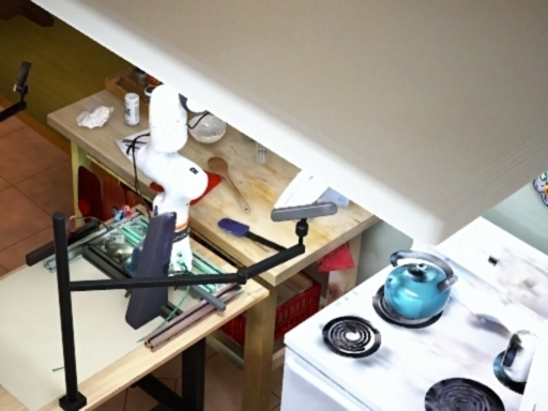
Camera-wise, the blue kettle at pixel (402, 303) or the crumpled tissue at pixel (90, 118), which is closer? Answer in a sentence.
Between the crumpled tissue at pixel (90, 118) and the blue kettle at pixel (402, 303), the nearer to the camera turns out to be the blue kettle.

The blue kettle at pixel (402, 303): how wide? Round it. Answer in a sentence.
For the blue kettle at pixel (402, 303), the width is 0.2 m.

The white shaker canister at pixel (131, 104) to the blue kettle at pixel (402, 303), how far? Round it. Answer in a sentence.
The white shaker canister at pixel (131, 104) and the blue kettle at pixel (402, 303) sit about 1.3 m from each other.

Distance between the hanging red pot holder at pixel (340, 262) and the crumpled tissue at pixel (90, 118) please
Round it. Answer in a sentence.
A straight line from the hanging red pot holder at pixel (340, 262) to the crumpled tissue at pixel (90, 118) would be 1.1 m long.

